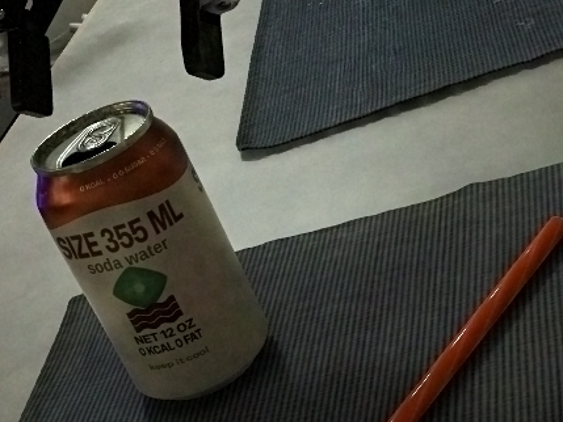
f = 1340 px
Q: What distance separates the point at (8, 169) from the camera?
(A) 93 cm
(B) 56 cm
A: A
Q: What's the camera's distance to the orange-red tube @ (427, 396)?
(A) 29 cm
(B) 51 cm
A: B
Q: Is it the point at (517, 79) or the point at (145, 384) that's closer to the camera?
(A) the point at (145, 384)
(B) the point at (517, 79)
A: A
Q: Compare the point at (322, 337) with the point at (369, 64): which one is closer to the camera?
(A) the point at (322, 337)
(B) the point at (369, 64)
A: A
